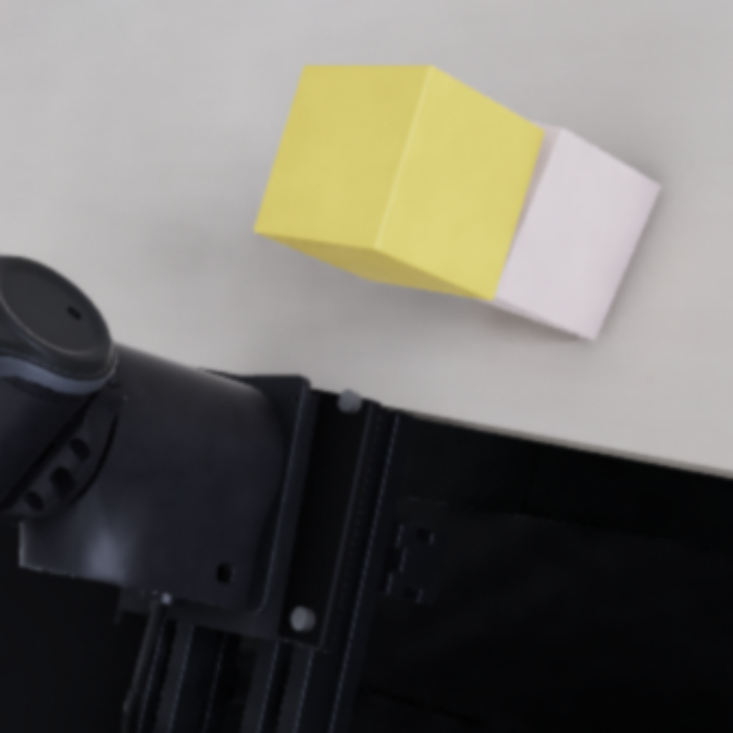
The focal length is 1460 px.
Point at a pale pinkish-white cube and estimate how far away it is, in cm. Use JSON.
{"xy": [549, 262], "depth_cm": 50.0}
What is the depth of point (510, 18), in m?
0.595
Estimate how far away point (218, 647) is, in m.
0.637
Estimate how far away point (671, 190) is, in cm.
51.7
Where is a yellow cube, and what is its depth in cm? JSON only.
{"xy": [420, 140], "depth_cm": 45.5}
